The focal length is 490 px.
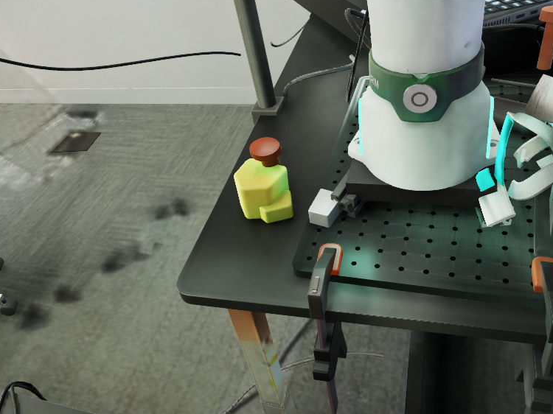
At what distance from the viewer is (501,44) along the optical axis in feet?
2.581

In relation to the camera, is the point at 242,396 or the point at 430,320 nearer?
the point at 430,320

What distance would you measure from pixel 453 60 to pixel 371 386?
1099mm

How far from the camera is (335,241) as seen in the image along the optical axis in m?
0.593

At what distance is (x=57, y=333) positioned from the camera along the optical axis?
1.701 meters

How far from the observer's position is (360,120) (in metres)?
0.586

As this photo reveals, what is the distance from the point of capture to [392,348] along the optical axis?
1431mm

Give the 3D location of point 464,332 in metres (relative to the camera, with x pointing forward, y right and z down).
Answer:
(0.501, 0.194, 0.130)

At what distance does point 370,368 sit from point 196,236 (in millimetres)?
879

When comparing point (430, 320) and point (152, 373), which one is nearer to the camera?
point (430, 320)

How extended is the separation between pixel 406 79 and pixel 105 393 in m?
1.387

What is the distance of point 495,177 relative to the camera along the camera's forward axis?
0.554 m

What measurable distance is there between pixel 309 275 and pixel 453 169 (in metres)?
0.204

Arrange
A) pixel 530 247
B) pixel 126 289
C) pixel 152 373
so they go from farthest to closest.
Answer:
pixel 126 289
pixel 152 373
pixel 530 247

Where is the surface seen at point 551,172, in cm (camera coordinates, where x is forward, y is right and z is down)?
(48.8, 27.6, -3.4)

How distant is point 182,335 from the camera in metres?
1.600

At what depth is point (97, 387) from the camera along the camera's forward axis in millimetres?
1511
